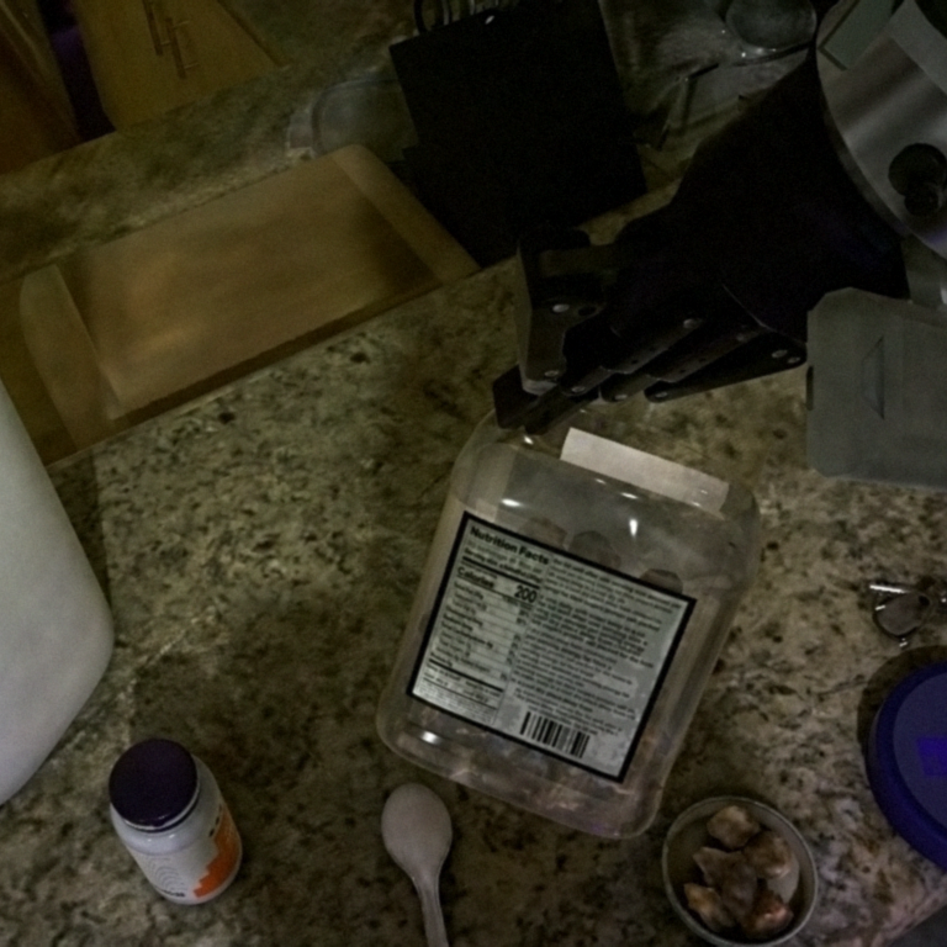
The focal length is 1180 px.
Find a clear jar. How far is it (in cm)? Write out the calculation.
Location: (501, 680)
Edge pixels: (435, 530), (724, 643)
Span in pixels = sqrt((724 - 435)^2 + (643 - 530)^2) = 310 px
Actual span: about 11.9 cm
Depth = focal length * actual span / span in pixels = 1180 * 11.9 / 310 = 45.3 cm
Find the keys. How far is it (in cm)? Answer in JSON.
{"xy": [904, 607], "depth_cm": 67.0}
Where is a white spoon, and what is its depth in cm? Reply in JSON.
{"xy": [416, 839], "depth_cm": 59.9}
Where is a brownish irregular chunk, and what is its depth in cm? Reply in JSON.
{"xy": [770, 910], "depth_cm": 56.4}
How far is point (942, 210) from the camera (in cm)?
29.4
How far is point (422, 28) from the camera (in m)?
0.949
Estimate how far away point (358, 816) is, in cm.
62.2
